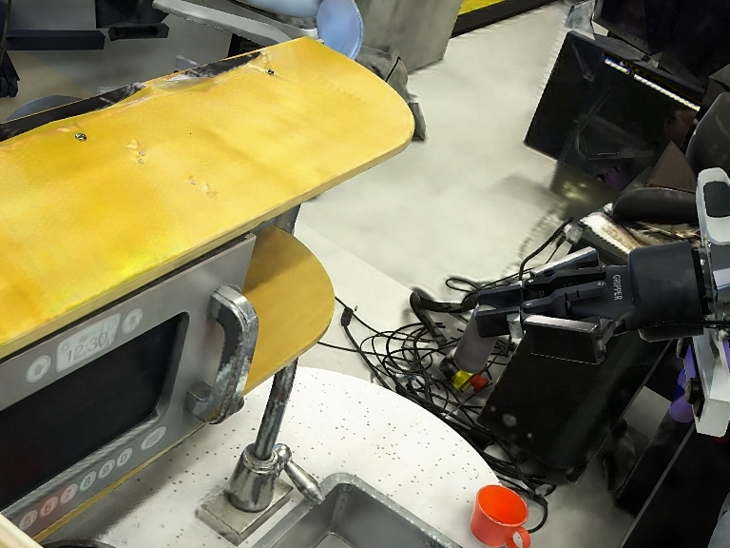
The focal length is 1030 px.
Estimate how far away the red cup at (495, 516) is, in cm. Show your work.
True size ≈ 5.9 cm
Opposite edges: (471, 516), (528, 516)
Size in the image = 528 - 471 = 57 px
Distance = focal length * true size / size in the image = 1030 * 5.9 / 57 = 106.6 cm
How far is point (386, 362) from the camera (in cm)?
220.9
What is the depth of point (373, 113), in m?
0.871
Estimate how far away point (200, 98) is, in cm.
80.1
